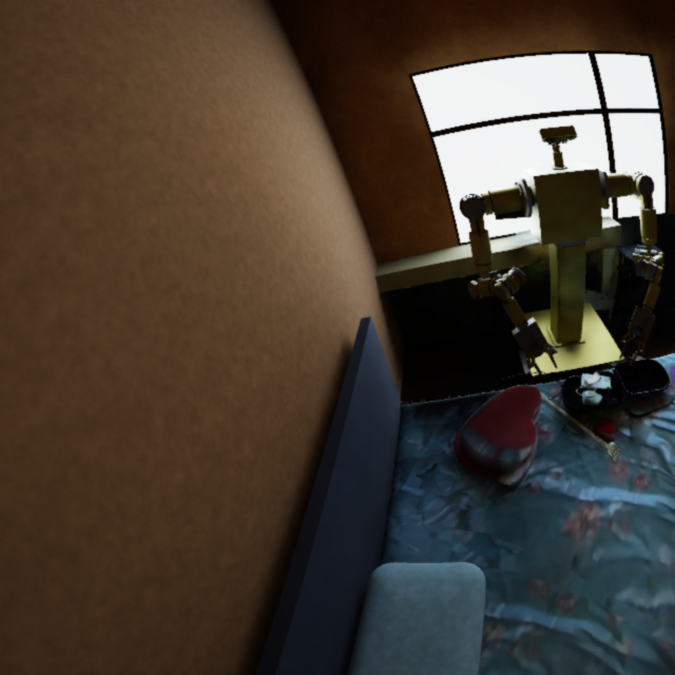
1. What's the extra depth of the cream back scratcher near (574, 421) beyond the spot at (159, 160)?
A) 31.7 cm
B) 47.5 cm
B
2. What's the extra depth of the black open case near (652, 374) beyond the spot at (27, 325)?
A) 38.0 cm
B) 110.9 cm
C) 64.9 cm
C
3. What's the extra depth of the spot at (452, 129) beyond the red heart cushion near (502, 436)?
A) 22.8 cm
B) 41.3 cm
B
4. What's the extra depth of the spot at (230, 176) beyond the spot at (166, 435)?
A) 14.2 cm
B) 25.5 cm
B
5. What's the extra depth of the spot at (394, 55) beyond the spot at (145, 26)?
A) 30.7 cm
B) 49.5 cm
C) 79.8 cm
C
